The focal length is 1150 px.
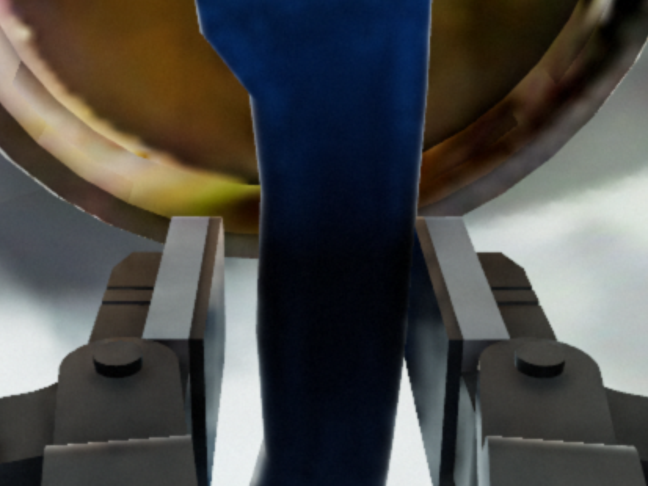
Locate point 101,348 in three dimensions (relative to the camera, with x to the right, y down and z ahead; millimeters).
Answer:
(-22, 11, 115)

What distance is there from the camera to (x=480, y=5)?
7.02 inches

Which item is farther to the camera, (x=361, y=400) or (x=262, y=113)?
(x=361, y=400)

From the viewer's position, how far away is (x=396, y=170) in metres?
0.143

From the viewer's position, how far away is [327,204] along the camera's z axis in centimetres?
14.4

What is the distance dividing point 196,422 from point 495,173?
0.078 metres

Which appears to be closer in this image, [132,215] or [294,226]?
[294,226]

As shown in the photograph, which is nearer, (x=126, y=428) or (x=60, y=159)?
(x=126, y=428)

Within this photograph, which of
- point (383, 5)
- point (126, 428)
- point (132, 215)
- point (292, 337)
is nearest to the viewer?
point (126, 428)

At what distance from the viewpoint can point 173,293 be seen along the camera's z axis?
0.132 meters

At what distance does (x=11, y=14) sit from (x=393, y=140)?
6.6 cm

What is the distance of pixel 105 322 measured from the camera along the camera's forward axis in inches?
5.25

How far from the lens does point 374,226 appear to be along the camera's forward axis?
14.6 cm

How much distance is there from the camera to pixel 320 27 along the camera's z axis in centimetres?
13.2

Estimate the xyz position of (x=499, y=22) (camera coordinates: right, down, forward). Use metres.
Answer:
(0.027, -0.034, 0.180)

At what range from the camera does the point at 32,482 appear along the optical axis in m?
0.109

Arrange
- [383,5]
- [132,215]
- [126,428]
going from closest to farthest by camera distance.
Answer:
[126,428]
[383,5]
[132,215]

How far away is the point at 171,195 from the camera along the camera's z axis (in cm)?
18.4

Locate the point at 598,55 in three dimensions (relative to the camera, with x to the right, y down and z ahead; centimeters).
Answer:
(4.1, -2.8, 17.5)

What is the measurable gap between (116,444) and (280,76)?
0.186 feet

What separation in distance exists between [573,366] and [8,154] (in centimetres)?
9.5

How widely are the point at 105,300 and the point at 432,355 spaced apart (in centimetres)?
4.0

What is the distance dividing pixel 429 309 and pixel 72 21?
0.073 meters
